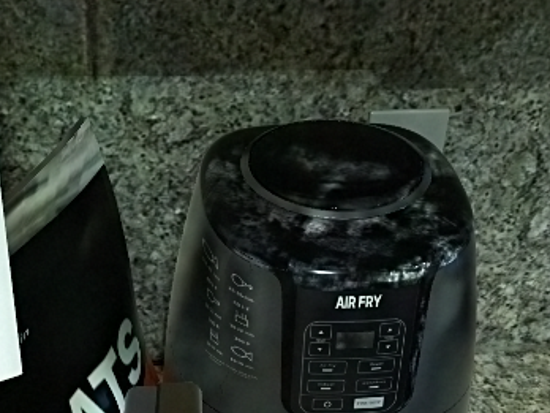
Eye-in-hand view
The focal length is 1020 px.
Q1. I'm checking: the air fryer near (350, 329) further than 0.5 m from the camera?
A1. yes

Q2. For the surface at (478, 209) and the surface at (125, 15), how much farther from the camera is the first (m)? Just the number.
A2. 0.172

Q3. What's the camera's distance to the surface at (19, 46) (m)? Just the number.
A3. 0.875

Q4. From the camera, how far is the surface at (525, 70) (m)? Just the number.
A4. 0.969

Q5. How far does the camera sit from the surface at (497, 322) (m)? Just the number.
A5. 1.137

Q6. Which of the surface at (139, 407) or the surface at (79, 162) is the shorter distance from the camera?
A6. surface at (139, 407)

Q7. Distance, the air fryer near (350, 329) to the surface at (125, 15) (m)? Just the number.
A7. 0.337

